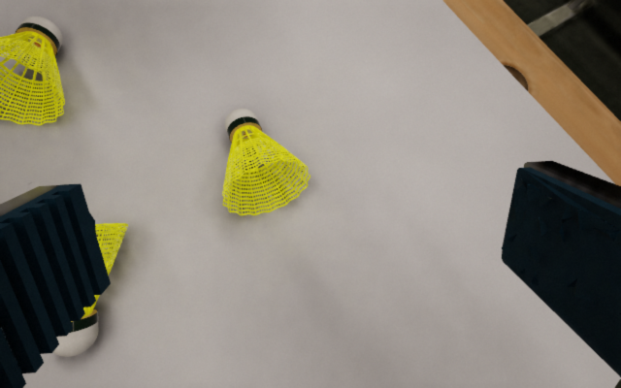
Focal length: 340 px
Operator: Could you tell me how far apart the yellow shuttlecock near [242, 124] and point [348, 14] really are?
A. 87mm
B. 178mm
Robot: B. 178mm
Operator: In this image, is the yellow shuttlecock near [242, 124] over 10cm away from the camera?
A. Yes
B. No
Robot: A. Yes
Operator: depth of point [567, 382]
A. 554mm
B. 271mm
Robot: B. 271mm
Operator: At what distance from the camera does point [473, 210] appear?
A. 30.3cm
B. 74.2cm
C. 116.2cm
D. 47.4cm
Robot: A. 30.3cm
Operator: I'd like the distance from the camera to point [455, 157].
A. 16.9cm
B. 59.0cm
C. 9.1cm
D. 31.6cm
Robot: D. 31.6cm
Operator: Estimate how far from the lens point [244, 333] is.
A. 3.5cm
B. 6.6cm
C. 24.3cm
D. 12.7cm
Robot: C. 24.3cm
